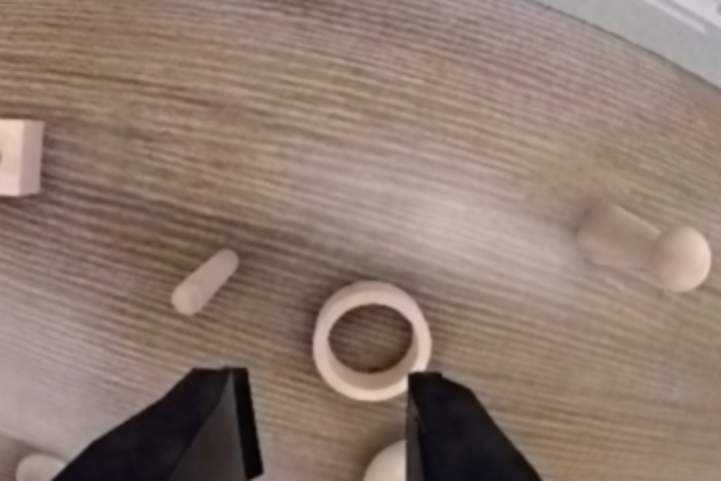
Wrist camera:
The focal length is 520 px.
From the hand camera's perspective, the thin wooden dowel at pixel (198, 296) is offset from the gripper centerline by 1 centimeter up.
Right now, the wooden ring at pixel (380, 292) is 9 centimeters from the gripper tips.
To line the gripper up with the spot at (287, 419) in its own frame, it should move 2 centimeters left and 6 centimeters down.
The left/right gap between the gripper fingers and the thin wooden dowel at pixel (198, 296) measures 4 centimeters left.
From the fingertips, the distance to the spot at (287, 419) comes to 11 centimeters.
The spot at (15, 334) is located 17 centimeters from the end effector's fingertips.
